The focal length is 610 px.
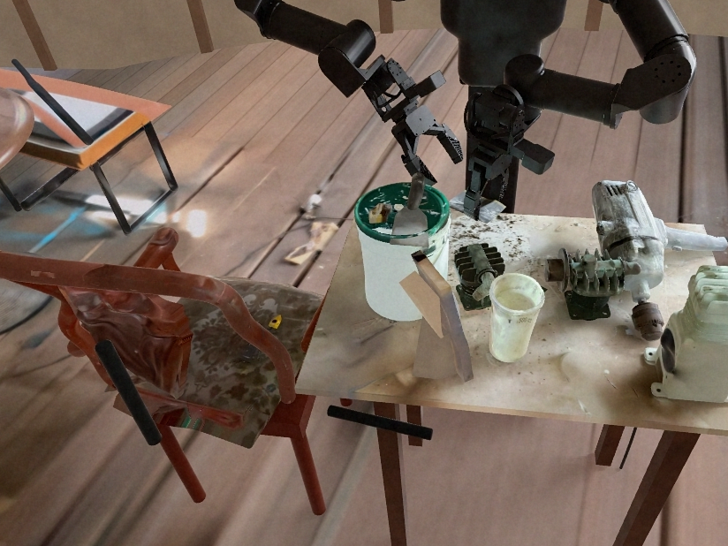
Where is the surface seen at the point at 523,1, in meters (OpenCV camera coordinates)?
(0.319, -0.544, 1.200)

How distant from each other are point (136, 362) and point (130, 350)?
49 mm

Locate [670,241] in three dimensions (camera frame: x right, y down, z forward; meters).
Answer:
(0.662, -0.068, 1.277)

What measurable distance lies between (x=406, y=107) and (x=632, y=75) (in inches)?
17.22

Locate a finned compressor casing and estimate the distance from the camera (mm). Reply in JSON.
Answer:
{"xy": [704, 349], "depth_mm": 984}

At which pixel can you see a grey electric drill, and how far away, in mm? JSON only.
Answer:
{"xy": [618, 219], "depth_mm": 1249}

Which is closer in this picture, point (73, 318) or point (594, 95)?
point (594, 95)

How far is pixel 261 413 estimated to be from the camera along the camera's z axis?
1.496m

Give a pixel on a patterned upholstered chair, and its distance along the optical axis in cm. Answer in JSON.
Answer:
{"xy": [207, 380], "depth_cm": 158.9}

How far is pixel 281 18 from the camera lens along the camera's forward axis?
1251 mm

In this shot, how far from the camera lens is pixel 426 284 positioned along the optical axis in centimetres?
100.5

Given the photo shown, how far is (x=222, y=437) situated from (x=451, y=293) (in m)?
0.790

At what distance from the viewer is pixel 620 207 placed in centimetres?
126.0

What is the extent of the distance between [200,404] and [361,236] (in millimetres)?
667

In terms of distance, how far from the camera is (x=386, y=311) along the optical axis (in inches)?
49.56

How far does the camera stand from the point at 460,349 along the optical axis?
42.01 inches

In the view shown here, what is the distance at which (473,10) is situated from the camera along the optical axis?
48.51 inches

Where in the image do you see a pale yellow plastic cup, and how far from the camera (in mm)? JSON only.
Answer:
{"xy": [516, 306], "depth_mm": 1102}

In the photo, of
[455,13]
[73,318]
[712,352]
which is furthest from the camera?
[73,318]

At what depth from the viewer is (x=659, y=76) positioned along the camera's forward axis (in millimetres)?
1017

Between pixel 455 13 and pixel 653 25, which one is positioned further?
pixel 455 13
